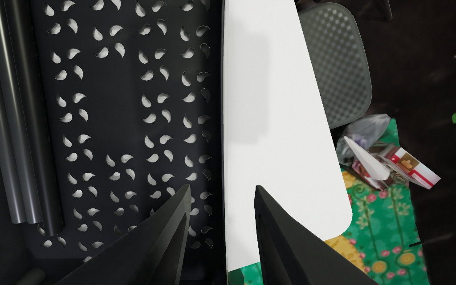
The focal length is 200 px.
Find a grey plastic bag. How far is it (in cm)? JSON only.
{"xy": [369, 132], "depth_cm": 70.2}
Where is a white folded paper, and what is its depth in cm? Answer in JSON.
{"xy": [370, 168], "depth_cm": 77.1}
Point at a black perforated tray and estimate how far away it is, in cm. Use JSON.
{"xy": [30, 265], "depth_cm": 18.7}
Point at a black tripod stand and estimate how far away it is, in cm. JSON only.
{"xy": [389, 18], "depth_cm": 76.2}
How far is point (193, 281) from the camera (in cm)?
18.9
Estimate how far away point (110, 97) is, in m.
0.159
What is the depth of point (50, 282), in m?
0.186
